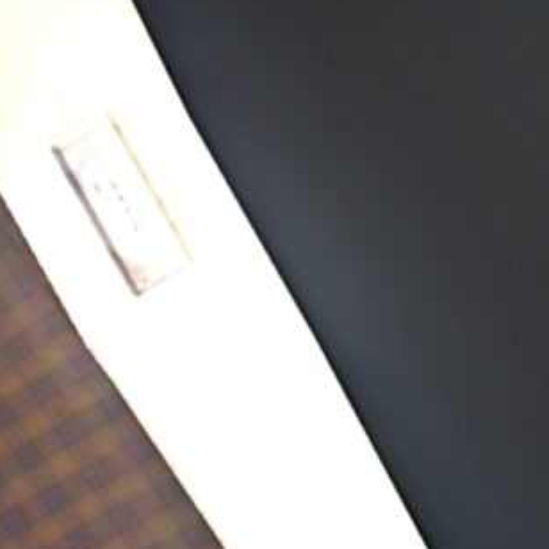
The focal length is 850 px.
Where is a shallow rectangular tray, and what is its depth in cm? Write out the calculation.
Position in the image: (86, 163)
Edge pixels: (74, 126), (164, 285)
Size in the image = sqrt((164 - 74)^2 + (285 - 126)^2) = 183 px
Actual size: about 22.6 cm
Distance = focal length * actual size / size in the image = 850 * 22.6 / 183 = 105.0 cm
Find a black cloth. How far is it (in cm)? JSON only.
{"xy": [548, 52], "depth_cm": 100.0}
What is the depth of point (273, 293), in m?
1.019
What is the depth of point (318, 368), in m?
1.005
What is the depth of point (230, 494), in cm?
100.1
